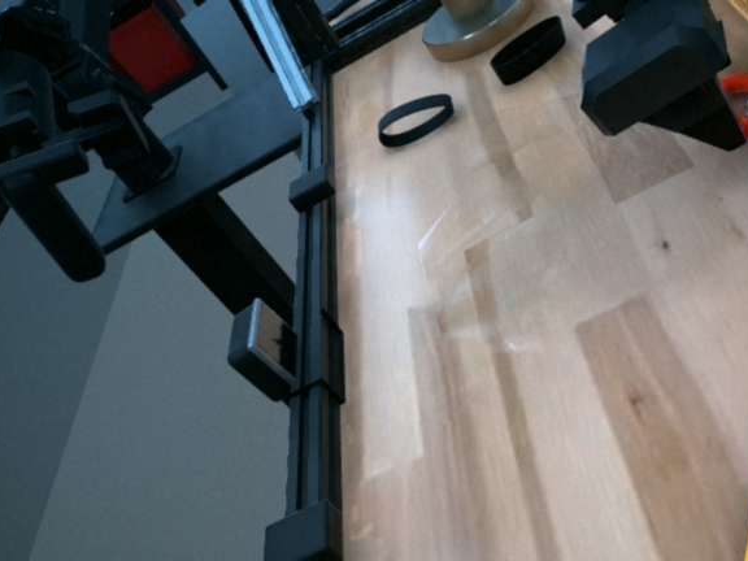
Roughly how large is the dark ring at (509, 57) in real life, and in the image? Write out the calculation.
Actual size ≈ 6.1 cm
Edges: (497, 75), (563, 26)
Size in the image = √((563 − 497)² + (75 − 26)²) = 82 px
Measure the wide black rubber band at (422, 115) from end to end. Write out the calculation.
Actual size ≈ 6.1 cm
Edges: (378, 138), (451, 101)
Size in the image = √((451 − 378)² + (138 − 101)²) = 82 px
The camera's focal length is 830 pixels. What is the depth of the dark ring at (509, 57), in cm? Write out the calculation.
Distance from the camera = focal length × actual size ÷ size in the image = 830 × 6.1 ÷ 82 = 61.7 cm
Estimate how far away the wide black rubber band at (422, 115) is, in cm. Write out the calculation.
Distance from the camera = focal length × actual size ÷ size in the image = 830 × 6.1 ÷ 82 = 61.7 cm
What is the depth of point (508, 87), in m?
0.616
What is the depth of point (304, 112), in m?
0.699
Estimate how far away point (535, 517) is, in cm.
33.9
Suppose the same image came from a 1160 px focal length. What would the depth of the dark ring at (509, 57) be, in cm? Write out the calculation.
Distance from the camera = focal length × actual size ÷ size in the image = 1160 × 6.1 ÷ 82 = 86.3 cm
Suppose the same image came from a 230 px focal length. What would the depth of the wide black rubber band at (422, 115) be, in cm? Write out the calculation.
Distance from the camera = focal length × actual size ÷ size in the image = 230 × 6.1 ÷ 82 = 17.1 cm
